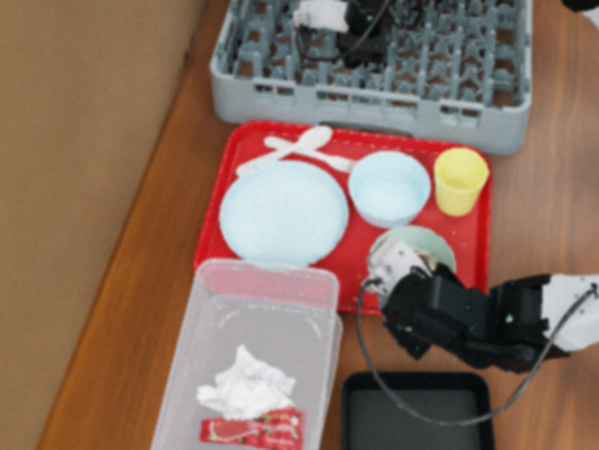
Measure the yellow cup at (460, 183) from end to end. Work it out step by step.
Actual size ≈ 9.9 cm
Opposite edges: (460, 147), (460, 215)
Size in pixels = 215 - 147 = 68 px
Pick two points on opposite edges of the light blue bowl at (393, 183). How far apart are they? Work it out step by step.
Actual size ≈ 11.9 cm
Opposite edges: (349, 189), (430, 189)
Size in pixels = 430 - 349 = 81 px
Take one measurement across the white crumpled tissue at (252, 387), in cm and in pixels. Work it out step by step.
Actual size ≈ 8.1 cm
Opposite edges: (232, 418), (268, 365)
Size in pixels = sqrt((268 - 232)^2 + (418 - 365)^2) = 64 px
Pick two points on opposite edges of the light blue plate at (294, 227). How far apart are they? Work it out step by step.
Actual size ≈ 18.5 cm
Opposite edges: (221, 204), (347, 219)
Size in pixels = sqrt((347 - 221)^2 + (219 - 204)^2) = 127 px
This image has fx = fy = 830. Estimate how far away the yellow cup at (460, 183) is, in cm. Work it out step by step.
Distance from the camera = focal length * actual size / size in pixels = 830 * 9.9 / 68 = 120.8 cm
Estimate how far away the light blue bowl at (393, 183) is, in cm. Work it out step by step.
Distance from the camera = focal length * actual size / size in pixels = 830 * 11.9 / 81 = 121.9 cm
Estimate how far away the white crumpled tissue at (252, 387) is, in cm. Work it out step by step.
Distance from the camera = focal length * actual size / size in pixels = 830 * 8.1 / 64 = 105.0 cm
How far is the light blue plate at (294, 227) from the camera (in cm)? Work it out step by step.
Distance from the camera = focal length * actual size / size in pixels = 830 * 18.5 / 127 = 120.9 cm
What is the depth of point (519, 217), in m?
1.233
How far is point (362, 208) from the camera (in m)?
1.226
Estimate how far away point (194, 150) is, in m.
1.290
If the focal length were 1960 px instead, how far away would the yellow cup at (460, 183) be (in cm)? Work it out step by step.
Distance from the camera = focal length * actual size / size in pixels = 1960 * 9.9 / 68 = 285.4 cm
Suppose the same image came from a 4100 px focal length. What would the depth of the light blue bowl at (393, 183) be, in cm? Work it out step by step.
Distance from the camera = focal length * actual size / size in pixels = 4100 * 11.9 / 81 = 602.3 cm
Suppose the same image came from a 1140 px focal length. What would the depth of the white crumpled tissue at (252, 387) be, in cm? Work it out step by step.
Distance from the camera = focal length * actual size / size in pixels = 1140 * 8.1 / 64 = 144.3 cm
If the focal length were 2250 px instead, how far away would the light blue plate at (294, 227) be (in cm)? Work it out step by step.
Distance from the camera = focal length * actual size / size in pixels = 2250 * 18.5 / 127 = 327.8 cm
